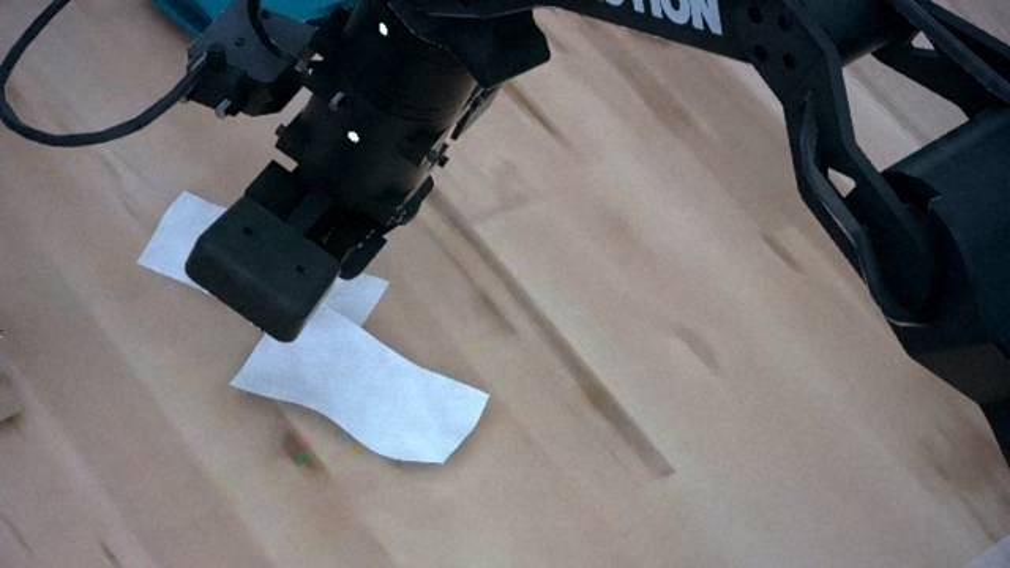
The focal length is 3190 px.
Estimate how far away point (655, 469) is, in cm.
136.2
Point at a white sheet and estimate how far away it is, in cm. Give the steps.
Location: (354, 387)
Edges: (262, 338), (468, 434)
Size in pixels = √((468 - 262)² + (434 - 338)²) = 227 px
True size ≈ 10.2 cm
Depth = focal length · true size / size in pixels = 3190 · 10.2 / 227 = 143.3 cm
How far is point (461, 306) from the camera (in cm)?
141.8
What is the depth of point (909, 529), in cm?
135.3
